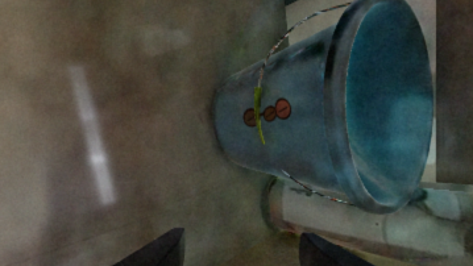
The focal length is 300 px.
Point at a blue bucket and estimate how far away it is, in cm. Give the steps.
Location: (352, 69)
Opposite edges: (264, 59), (433, 122)
Apparent size = sqrt((433 - 264)^2 + (122 - 59)^2) = 180 px
Physical size ≈ 33.7 cm
Distance from the camera = focal length * physical size / apparent size = 300 * 33.7 / 180 = 56.2 cm
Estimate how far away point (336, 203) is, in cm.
60.4
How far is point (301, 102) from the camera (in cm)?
42.6
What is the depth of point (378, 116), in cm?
60.7
